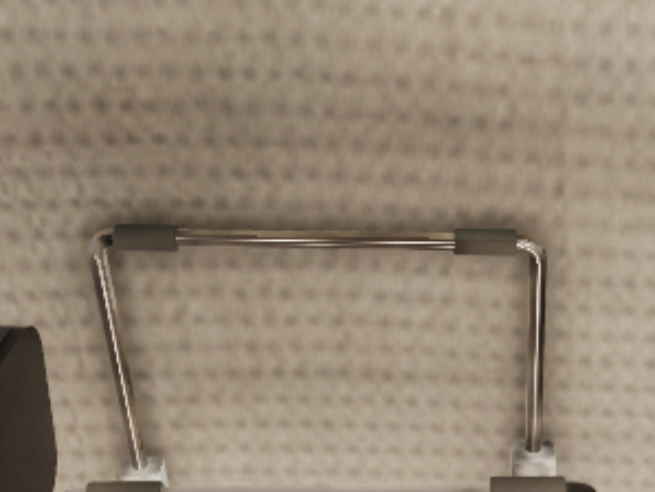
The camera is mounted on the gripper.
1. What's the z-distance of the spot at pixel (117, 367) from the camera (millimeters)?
419mm
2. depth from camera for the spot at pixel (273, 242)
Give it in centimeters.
39cm
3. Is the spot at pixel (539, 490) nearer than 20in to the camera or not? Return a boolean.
true
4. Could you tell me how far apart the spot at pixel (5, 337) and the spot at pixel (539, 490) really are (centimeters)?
22cm
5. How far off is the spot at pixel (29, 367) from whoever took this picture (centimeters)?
13cm
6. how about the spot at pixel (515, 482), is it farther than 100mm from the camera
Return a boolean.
true
